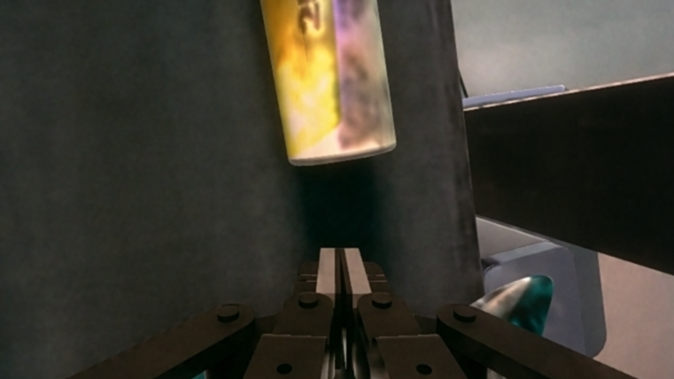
Question: Looking at the image, how far left or right of the fingertips is pixel column 600, row 235? No need to be exact.
Answer: Right by 23 centimeters

Question: What move in the plane at right angles to the fingers makes the tool tip face pixel column 597, row 131 head-on? No need to be exact.
Answer: Right by 21 centimeters; up by 4 centimeters

Question: can u tell if pixel column 639, row 223 is left or right of gripper
Answer: Right

